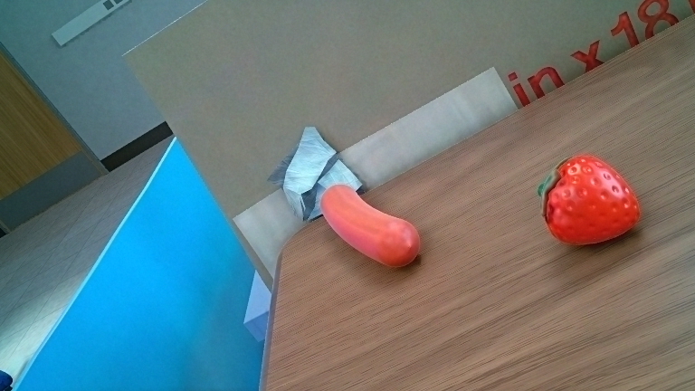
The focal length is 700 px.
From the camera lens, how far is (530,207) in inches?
14.20

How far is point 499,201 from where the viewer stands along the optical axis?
382 millimetres

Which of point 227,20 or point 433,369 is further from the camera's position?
point 227,20

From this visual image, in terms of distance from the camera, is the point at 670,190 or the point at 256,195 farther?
the point at 256,195

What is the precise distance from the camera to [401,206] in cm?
44.0

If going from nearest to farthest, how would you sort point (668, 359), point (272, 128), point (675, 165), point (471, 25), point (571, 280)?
point (668, 359) < point (571, 280) < point (675, 165) < point (471, 25) < point (272, 128)

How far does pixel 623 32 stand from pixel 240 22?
0.820ft

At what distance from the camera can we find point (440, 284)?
1.147ft

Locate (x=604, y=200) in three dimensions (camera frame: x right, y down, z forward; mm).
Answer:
(106, 2, 287)

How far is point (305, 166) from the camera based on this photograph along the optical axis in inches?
19.18

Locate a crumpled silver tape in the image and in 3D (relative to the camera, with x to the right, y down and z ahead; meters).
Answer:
[299, 176], at (-0.033, -0.013, 0.489)

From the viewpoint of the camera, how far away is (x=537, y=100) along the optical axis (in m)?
0.46

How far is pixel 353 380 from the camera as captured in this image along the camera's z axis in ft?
1.07

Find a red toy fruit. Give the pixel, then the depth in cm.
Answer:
(598, 214), 28.8 cm

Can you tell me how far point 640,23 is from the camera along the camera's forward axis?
0.45 m

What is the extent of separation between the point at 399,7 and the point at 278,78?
94 mm

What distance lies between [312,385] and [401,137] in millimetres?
201

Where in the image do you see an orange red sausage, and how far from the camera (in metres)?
(344, 208), 0.418 metres

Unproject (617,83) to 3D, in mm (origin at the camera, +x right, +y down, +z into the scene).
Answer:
(161, -67, 416)

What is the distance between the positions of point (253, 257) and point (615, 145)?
0.27m
